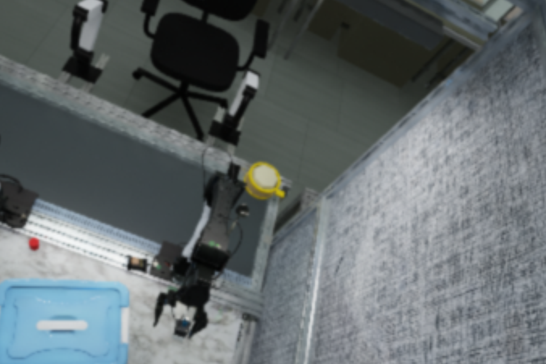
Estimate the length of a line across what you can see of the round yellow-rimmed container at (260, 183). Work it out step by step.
Physical size ≈ 13.8 cm
Opposite edges: (261, 163), (265, 198)
Size in the image = √((265 − 261)² + (198 − 163)²) = 35 px
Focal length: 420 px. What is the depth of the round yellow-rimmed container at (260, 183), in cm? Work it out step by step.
Distance = focal length × physical size / size in the image = 420 × 13.8 / 35 = 165.6 cm
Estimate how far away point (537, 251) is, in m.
0.557
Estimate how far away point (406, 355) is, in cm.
72.7
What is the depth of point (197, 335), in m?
1.361
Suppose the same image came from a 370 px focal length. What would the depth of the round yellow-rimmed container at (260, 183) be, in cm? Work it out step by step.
Distance = focal length × physical size / size in the image = 370 × 13.8 / 35 = 145.9 cm
